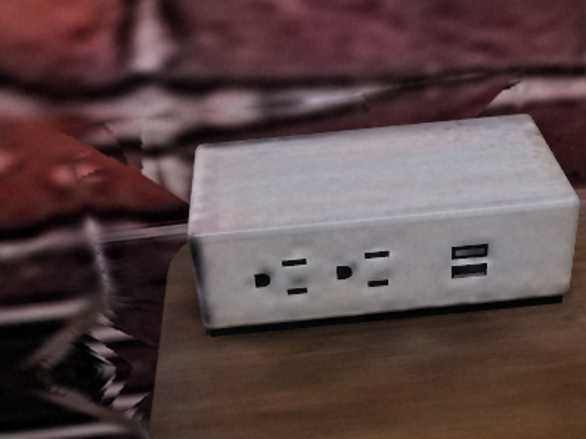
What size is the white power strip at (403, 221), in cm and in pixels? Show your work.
Real size ≈ 13.8 cm
Endpoints: (187, 242), (579, 205)
Size in the image = √((579 - 187)² + (242 - 205)²) = 394 px
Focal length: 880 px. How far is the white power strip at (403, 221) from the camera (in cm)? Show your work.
Depth = focal length · real size / size in the image = 880 · 13.8 / 394 = 30.8 cm
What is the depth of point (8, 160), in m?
0.375
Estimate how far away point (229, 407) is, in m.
0.309
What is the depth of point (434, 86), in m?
0.374
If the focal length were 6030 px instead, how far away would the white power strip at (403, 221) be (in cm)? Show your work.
Depth = focal length · real size / size in the image = 6030 · 13.8 / 394 = 211.2 cm
